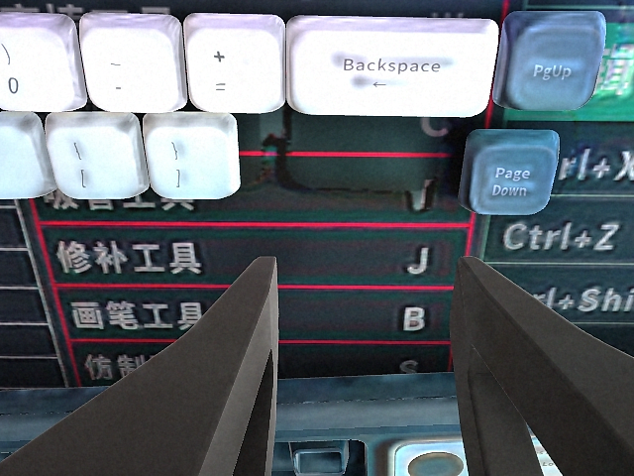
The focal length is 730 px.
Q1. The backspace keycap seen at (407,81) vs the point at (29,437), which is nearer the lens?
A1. The backspace keycap seen at (407,81) is the nearer one.

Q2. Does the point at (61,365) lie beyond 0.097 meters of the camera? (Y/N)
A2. Y

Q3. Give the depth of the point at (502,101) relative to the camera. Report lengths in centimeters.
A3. That's 12.8 centimeters.

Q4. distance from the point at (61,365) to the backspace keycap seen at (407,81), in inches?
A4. Roughly 4.4 inches in a straight line.

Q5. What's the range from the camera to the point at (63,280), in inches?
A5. It's roughly 6.5 inches from the lens.

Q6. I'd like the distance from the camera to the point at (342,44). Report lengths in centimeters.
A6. 12.1 centimeters.

